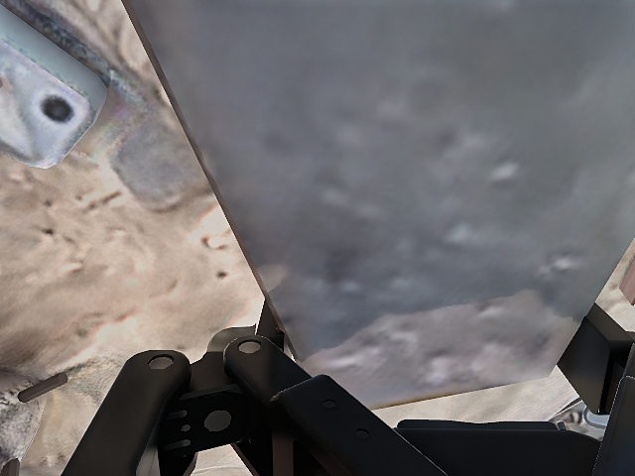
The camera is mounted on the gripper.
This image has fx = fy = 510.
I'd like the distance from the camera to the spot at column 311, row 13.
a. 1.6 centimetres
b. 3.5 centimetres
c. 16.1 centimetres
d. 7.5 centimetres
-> d. 7.5 centimetres
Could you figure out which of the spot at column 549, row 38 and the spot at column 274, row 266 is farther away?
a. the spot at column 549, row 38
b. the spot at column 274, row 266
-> b. the spot at column 274, row 266
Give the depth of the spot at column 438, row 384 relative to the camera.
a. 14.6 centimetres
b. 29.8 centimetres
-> a. 14.6 centimetres
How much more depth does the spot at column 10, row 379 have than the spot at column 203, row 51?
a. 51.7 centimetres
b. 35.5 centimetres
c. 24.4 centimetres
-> c. 24.4 centimetres
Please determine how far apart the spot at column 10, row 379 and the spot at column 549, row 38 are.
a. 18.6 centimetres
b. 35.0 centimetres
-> b. 35.0 centimetres
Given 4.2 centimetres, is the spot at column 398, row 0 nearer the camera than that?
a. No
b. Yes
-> a. No
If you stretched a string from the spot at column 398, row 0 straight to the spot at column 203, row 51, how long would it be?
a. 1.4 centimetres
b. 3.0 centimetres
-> b. 3.0 centimetres
